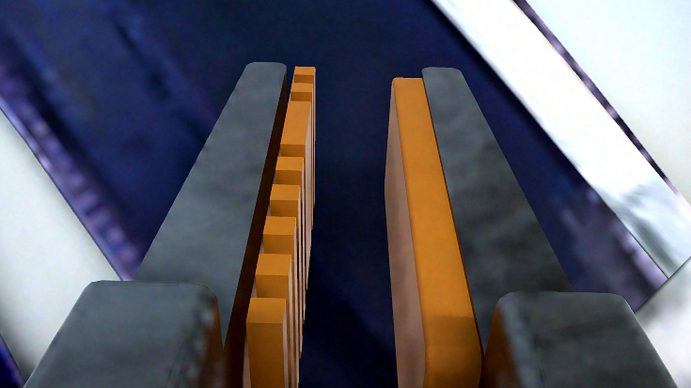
Q1. Estimate depth: the spot at pixel (435, 26).
A1. About 3.8 inches.

Q2. Estimate how far from the lens the spot at pixel (667, 111) is.
A2. About 4.2 inches.

Q3. Between the spot at pixel (217, 240) and the spot at pixel (61, 30), which is nearer the lens?
A3. The spot at pixel (217, 240).

Q4. How far off is the spot at pixel (217, 240) from the spot at pixel (435, 26)?
A4. About 2.6 inches.

